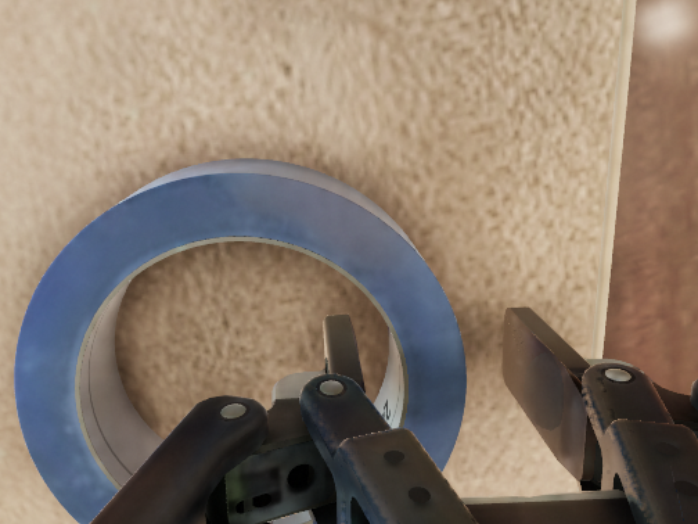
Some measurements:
pixel (81, 276) distance from viewpoint ... 13.8 cm.
pixel (81, 276) to the blue tape roll located at (87, 447) dist ... 4.4 cm.
est. distance pixel (83, 480) to pixel (213, 162) ... 8.5 cm.
distance camera to pixel (267, 307) ... 17.4 cm.
the blue tape roll located at (87, 447) depth estimate ... 15.0 cm.
pixel (267, 307) ↔ pixel (664, 31) distance ... 13.0 cm.
lens-to-pixel (276, 161) distance ... 16.0 cm.
